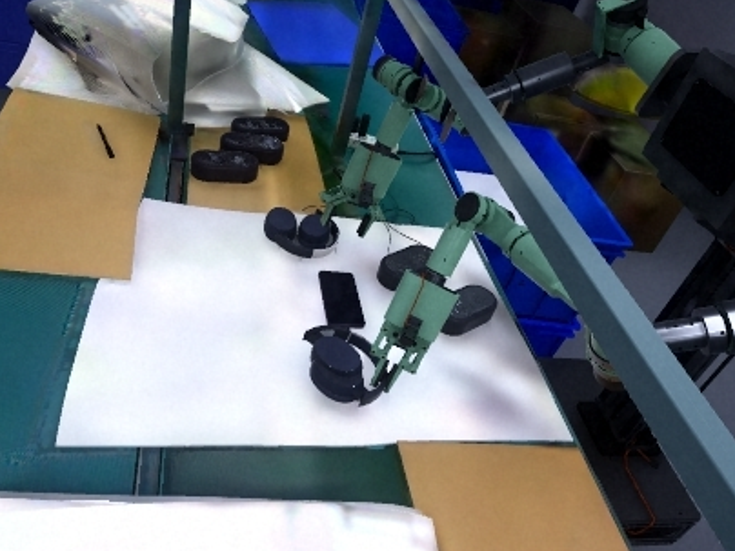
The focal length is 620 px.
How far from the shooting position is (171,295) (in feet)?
3.94

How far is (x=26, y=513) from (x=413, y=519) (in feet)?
1.75

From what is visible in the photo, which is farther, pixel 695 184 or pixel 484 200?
pixel 695 184

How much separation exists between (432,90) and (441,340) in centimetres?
51.8

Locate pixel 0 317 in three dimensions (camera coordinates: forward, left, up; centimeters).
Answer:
(106.7, 63.3, -7.2)

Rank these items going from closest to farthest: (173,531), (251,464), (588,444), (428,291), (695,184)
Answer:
(173,531)
(251,464)
(428,291)
(695,184)
(588,444)

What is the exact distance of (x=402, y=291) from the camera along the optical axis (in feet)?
3.41

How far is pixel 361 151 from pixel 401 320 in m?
0.38

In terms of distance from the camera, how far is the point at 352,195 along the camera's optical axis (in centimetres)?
128.4

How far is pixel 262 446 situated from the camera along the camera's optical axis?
999 mm

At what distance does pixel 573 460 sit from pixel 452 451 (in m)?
0.24

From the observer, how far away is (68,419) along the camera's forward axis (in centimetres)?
93.9

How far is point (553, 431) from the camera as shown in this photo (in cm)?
117.3

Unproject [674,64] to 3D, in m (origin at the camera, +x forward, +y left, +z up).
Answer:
(1.213, -0.597, 0.411)

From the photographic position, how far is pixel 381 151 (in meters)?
1.24

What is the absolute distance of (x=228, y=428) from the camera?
100.1cm

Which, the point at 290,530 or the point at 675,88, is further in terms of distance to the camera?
the point at 675,88
